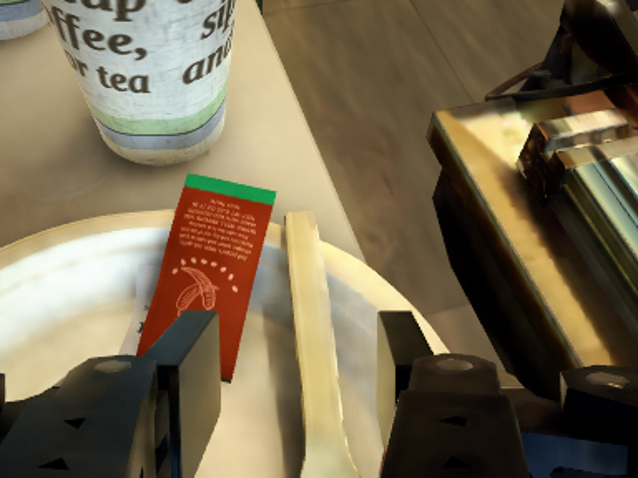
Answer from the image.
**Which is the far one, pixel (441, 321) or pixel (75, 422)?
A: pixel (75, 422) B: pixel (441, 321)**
B

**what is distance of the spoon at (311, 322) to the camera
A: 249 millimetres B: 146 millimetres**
A

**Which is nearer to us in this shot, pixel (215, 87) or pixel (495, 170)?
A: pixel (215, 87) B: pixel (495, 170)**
A

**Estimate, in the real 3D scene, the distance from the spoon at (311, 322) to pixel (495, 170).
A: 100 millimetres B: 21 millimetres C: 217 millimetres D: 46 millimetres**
C

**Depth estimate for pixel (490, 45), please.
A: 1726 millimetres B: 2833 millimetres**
A

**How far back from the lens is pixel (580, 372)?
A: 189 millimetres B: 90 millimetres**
B

